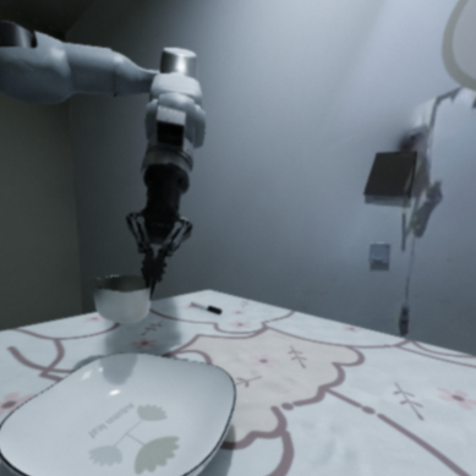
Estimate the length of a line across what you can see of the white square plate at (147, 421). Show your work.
Physical span ≈ 18.1 cm
Edges: (12, 411), (220, 445)
Span in the image = √((220 − 12)² + (445 − 411)²) = 211 px
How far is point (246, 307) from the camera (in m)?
0.709
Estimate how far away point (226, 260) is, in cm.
120.4
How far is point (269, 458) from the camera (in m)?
0.251
